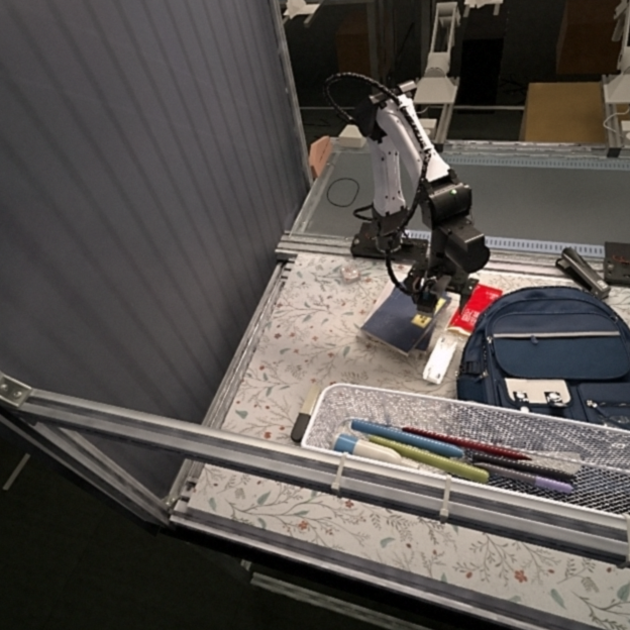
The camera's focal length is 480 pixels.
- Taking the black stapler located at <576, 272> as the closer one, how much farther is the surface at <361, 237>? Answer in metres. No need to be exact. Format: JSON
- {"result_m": 0.20}
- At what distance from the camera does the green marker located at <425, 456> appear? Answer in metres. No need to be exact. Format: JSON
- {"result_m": 0.53}
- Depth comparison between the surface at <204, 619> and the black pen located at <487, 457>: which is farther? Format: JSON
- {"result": "surface at <204, 619>"}
